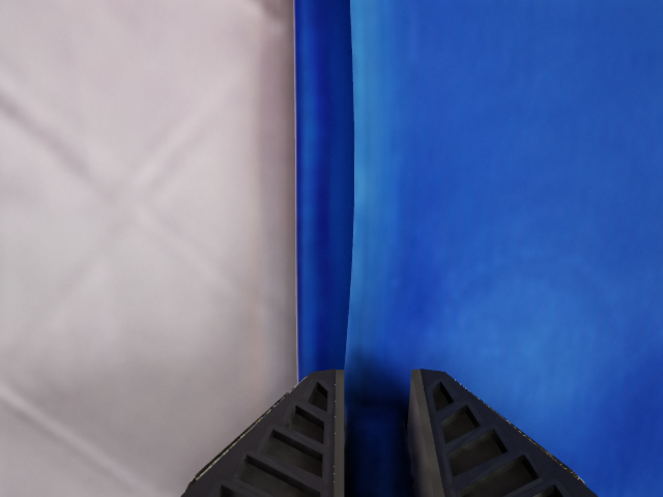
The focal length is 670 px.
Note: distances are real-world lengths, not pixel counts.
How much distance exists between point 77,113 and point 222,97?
21mm

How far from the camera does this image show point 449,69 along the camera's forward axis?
87mm

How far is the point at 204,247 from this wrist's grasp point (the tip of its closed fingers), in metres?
0.04

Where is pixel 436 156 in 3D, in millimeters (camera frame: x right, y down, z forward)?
(14, -12, 90)

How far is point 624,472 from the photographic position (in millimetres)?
103

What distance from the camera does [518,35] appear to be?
0.09 metres

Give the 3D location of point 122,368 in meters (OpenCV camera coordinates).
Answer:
(-0.033, 0.019, 0.106)

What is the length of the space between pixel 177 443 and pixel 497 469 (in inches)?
2.26

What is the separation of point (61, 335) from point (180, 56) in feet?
0.15

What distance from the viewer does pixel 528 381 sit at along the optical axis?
0.10 meters

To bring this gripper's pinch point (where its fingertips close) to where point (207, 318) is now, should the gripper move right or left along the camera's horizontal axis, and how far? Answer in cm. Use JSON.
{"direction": "left", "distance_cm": 2.6}

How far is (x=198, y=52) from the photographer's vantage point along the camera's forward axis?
96 millimetres

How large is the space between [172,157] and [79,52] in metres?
0.02

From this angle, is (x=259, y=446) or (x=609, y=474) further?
(x=609, y=474)

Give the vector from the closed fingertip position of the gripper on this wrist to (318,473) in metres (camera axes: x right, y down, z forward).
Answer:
(-0.008, -0.003, -0.019)

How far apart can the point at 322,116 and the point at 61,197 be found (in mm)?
40

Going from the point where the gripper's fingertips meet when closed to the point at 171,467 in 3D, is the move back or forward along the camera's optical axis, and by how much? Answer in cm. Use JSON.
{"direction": "forward", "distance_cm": 1.8}

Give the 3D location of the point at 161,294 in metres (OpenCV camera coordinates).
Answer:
(-0.026, 0.007, 0.104)

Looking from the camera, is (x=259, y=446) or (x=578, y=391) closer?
(x=259, y=446)

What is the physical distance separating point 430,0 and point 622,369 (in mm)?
59

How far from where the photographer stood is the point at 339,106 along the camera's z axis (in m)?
0.09

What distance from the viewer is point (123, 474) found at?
111 millimetres

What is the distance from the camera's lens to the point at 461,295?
0.09 metres

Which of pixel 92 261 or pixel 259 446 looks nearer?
pixel 259 446

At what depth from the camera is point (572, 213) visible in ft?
0.30
